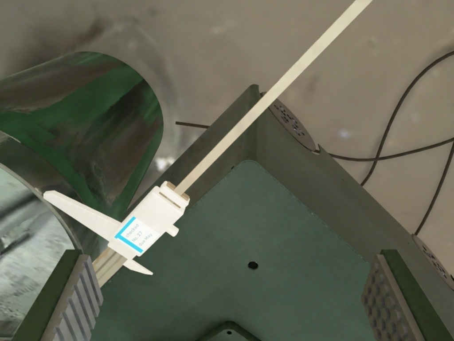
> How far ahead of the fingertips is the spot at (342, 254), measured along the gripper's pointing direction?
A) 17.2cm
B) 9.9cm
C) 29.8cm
A
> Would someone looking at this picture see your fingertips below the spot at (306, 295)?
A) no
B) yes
A
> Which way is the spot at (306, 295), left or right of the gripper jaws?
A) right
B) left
A
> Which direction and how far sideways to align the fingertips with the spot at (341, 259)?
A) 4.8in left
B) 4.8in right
B
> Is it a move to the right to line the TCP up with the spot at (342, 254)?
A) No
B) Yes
B
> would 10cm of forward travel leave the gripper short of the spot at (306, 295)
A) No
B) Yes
B
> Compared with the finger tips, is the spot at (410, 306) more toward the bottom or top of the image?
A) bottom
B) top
A
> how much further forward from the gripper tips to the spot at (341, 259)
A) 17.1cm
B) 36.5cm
A
